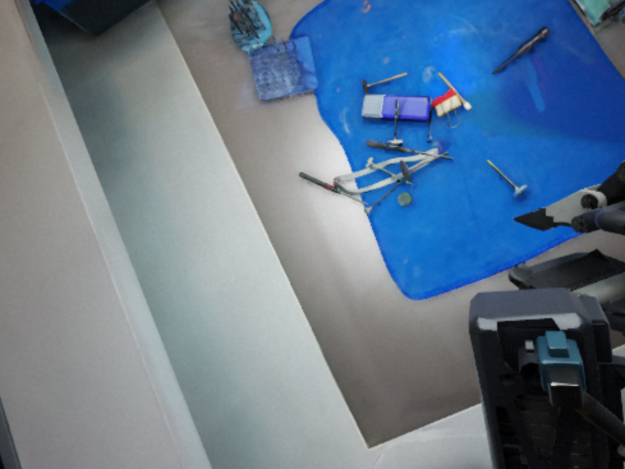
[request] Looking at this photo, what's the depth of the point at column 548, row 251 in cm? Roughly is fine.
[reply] Maybe 33 cm.
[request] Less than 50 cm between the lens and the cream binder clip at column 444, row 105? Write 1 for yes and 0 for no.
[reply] 1
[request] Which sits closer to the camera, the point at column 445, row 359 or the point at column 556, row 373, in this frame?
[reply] The point at column 556, row 373.
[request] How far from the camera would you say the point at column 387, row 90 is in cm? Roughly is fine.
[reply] The point at column 387, row 90 sits about 37 cm away.
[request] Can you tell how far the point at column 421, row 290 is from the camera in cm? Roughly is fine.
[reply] Roughly 35 cm.
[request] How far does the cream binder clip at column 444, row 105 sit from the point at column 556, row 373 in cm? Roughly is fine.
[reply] My estimate is 30 cm.
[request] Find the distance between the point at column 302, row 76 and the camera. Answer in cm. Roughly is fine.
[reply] Maybe 39 cm.
